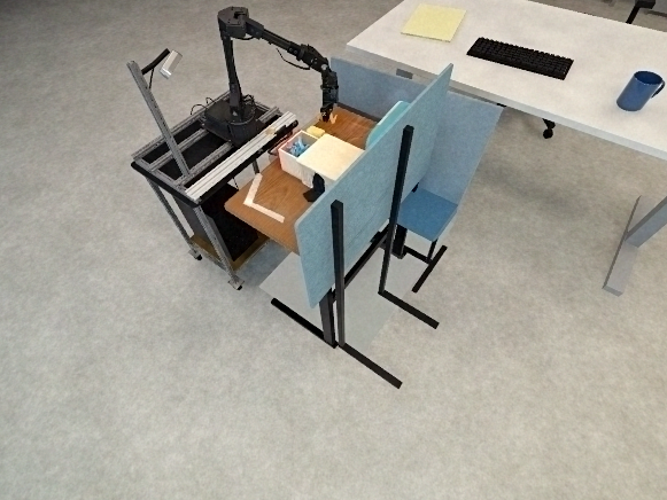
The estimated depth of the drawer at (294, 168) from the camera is 1.1 m.
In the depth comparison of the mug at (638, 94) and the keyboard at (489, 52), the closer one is the mug.
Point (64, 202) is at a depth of 2.0 m.
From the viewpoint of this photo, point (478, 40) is 1.5 m away.
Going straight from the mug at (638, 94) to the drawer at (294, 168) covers 1.1 m.
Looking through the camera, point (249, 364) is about 1.5 m away.
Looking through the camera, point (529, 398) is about 1.4 m away.
